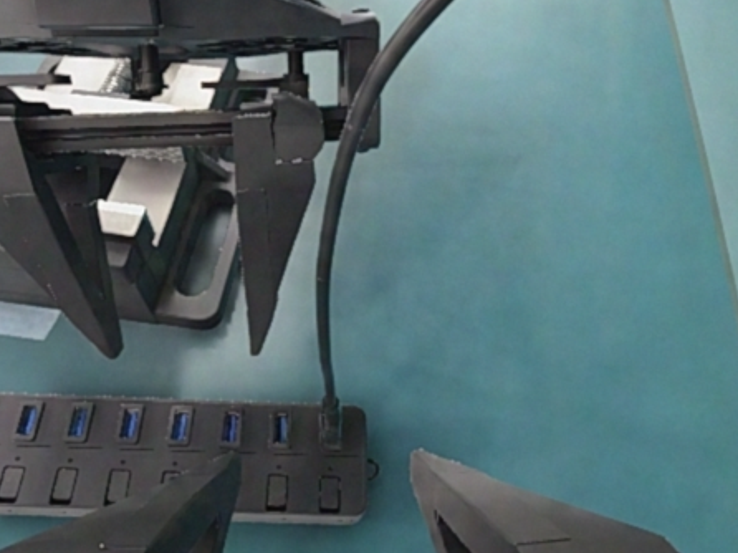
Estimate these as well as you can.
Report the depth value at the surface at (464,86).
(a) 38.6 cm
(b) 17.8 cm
(a)
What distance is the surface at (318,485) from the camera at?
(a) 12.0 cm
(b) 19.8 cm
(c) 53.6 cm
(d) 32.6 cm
(b)
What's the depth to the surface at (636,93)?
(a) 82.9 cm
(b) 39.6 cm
(b)
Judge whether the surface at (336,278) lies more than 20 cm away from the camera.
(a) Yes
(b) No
(a)
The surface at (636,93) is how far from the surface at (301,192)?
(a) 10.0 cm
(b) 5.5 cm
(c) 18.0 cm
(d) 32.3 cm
(d)
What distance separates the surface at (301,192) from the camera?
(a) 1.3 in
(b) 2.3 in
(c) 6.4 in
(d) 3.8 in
(c)
